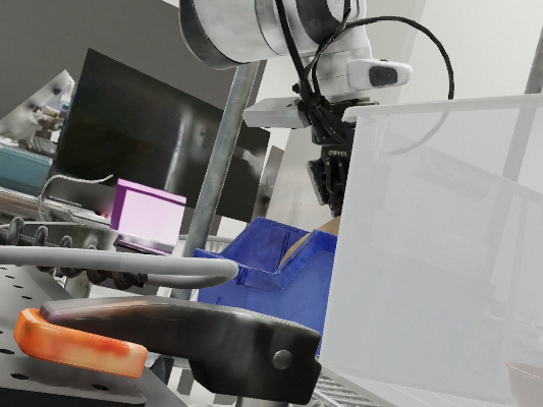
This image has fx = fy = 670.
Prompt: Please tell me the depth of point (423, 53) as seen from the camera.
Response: approximately 2637 mm

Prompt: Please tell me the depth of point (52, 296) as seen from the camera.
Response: approximately 417 mm

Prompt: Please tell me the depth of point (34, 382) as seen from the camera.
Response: approximately 198 mm

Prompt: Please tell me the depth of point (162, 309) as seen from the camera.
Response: approximately 217 mm

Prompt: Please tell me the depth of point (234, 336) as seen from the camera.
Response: approximately 233 mm

